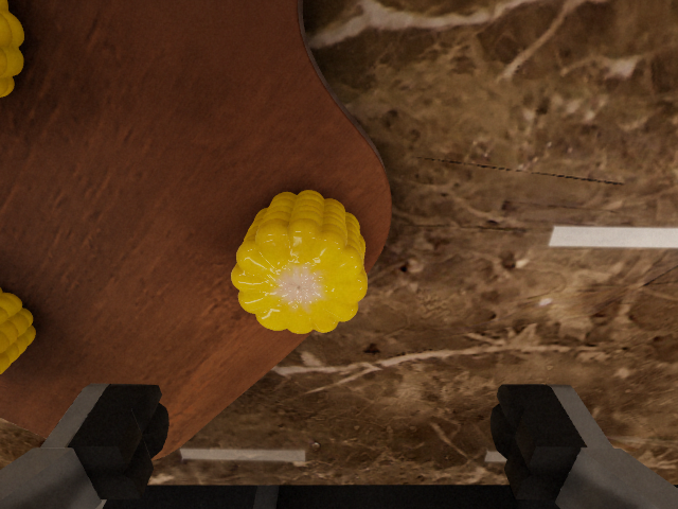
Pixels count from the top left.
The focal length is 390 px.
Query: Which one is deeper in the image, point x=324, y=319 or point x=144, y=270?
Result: point x=144, y=270
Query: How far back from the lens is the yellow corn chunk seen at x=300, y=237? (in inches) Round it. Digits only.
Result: 5
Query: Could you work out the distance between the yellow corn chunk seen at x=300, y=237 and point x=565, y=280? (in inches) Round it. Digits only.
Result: 5
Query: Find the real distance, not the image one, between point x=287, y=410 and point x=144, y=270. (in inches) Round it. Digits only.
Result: 5
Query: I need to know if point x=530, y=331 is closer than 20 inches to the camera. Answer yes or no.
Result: yes
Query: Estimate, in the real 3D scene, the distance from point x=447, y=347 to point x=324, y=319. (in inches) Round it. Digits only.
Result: 4
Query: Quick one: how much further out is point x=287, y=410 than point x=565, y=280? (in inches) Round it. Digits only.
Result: 2
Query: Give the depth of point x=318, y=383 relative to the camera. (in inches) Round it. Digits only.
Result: 9
